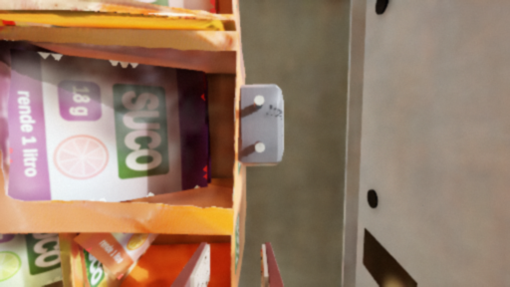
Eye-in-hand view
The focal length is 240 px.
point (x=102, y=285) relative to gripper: left by 10.3 centimetres, down by 3.0 centimetres and forward by 2.5 centimetres
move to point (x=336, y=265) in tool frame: right by 16.3 centimetres, down by 14.6 centimetres and forward by 29.1 centimetres
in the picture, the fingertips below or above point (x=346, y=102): below
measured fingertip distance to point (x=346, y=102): 33.7 centimetres
